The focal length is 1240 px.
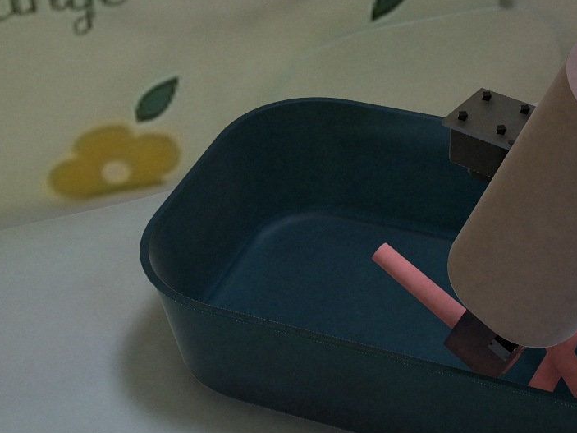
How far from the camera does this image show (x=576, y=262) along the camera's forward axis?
357mm

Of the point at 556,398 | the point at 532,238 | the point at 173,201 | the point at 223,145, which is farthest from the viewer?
the point at 223,145

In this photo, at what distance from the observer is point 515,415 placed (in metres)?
0.463

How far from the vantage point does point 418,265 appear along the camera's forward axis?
0.601 m

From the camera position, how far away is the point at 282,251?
0.615 m

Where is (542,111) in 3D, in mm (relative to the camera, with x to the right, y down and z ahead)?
(71, -29, 345)

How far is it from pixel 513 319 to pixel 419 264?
8.51 inches

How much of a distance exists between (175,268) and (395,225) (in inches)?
4.97

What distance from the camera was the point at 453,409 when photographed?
1.560ft

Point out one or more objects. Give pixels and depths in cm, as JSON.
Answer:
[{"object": "pink chalk stick", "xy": [416, 283], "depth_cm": 51.8}]

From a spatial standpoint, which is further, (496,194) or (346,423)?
(346,423)

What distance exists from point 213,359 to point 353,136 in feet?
0.493

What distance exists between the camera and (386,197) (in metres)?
0.620

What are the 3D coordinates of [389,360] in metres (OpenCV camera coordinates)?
(0.038, 0.054, 0.469)

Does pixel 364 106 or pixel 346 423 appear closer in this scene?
pixel 346 423

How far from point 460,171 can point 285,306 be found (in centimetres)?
10.7

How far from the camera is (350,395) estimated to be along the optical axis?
1.628ft

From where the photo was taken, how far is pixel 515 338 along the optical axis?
1.284 ft
